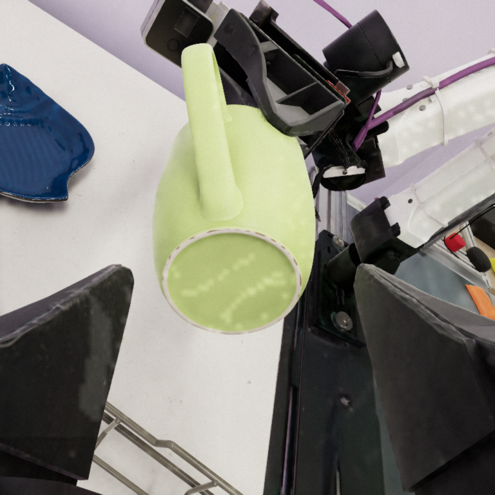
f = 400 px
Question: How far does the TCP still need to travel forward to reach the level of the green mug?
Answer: around 1.7 centimetres

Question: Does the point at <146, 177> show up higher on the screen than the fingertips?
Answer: yes

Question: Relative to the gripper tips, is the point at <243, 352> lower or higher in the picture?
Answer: lower

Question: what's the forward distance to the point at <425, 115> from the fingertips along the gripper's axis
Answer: around 23.9 centimetres

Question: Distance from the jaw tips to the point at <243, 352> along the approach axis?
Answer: around 11.2 centimetres

